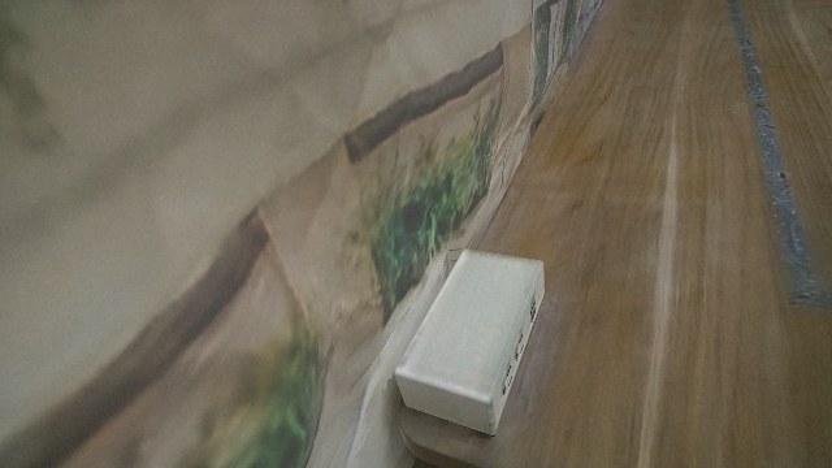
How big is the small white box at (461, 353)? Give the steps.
True size ≈ 14.1 cm
Opposite edges: (440, 417), (497, 253)
Apparent size = √((497 - 440)² + (417 - 253)²) = 174 px
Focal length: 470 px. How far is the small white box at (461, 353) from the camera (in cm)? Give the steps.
Distance from the camera = focal length · true size / apparent size = 470 · 14.1 / 174 = 38.1 cm
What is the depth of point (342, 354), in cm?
26.5
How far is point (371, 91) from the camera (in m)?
0.252
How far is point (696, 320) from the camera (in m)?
0.372
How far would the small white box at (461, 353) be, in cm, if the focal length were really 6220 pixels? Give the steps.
Distance from the camera = focal length · true size / apparent size = 6220 · 14.1 / 174 = 504.0 cm
